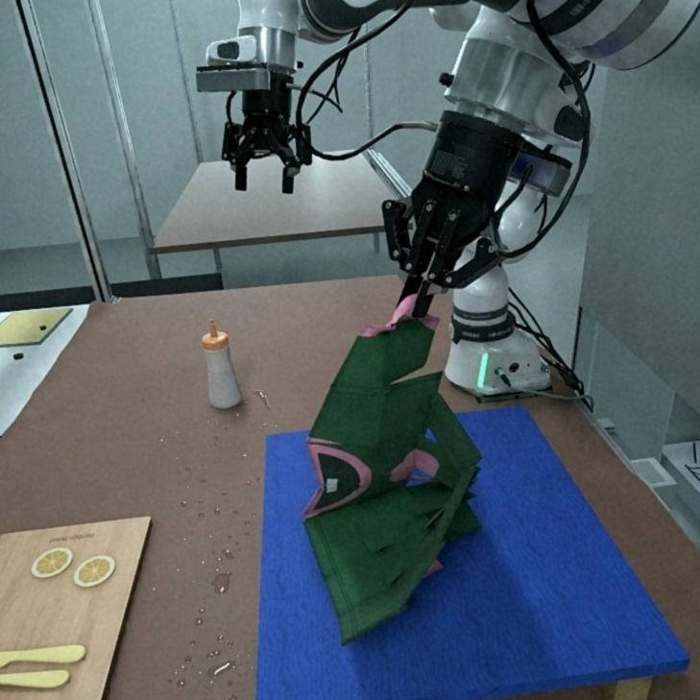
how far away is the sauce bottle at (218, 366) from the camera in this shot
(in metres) roughly 1.242 m
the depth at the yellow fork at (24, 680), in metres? roughly 0.730 m
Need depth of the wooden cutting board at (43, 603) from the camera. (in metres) roughly 0.841 m
